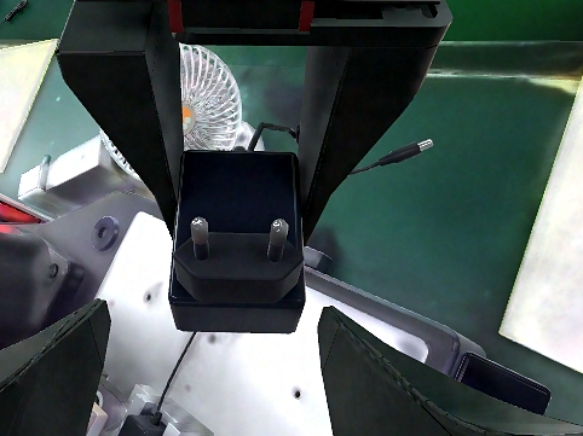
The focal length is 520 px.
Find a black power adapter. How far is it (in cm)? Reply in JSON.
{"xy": [235, 239], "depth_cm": 13.5}
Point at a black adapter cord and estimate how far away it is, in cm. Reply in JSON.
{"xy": [398, 153], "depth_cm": 31.6}
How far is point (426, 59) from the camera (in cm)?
11.8
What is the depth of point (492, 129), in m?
0.472
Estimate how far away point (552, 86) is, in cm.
45.6
